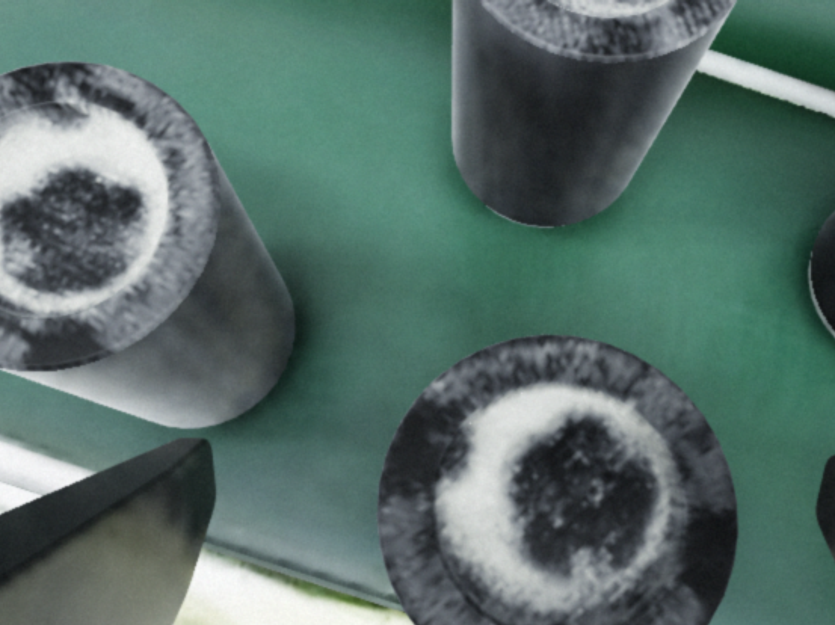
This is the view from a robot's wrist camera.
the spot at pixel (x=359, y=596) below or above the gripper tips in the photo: below
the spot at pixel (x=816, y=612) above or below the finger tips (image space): below
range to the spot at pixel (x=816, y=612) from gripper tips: 15 centimeters
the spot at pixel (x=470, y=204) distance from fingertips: 15 centimeters
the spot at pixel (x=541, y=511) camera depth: 13 centimeters
